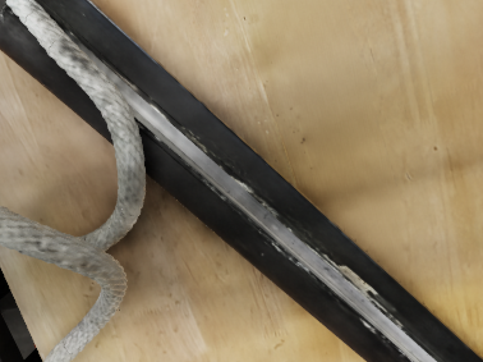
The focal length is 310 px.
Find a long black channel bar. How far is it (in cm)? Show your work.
Pixel: (237, 195)
Edges: (232, 248), (288, 181)
Span in the image = √((288 − 232)² + (248 − 181)²) = 87 px
Actual span ≈ 6.8 cm
Depth = focal length × actual span / span in the image = 310 × 6.8 / 87 = 24.2 cm
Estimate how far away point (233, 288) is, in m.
0.27
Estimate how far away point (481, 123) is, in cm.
24.2
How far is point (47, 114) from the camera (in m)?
0.24
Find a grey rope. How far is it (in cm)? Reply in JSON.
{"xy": [73, 251], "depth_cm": 18.4}
